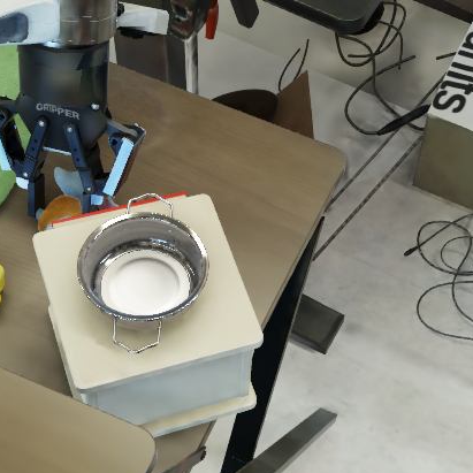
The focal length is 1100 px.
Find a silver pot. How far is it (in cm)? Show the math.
Position in the image: (138, 249)
Opposite edges: (101, 224), (181, 317)
Apparent size = √((181 − 101)² + (317 − 224)²) = 123 px
True size ≈ 9.8 cm
Distance from the camera = focal length × true size ÷ apparent size = 1100 × 9.8 ÷ 123 = 87.6 cm
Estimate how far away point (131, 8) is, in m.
0.958
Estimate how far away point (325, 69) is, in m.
2.056
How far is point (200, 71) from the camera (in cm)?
203.4
